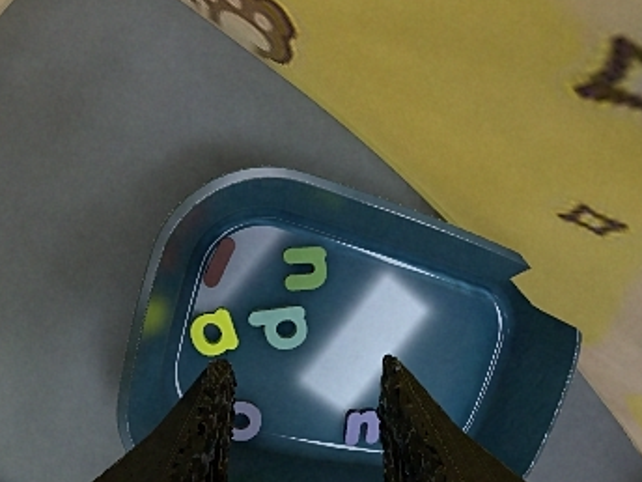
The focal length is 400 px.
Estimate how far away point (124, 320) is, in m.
0.22
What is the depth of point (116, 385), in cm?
21.7
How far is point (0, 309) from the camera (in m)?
0.20
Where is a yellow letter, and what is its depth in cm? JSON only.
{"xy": [224, 322], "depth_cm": 21.8}
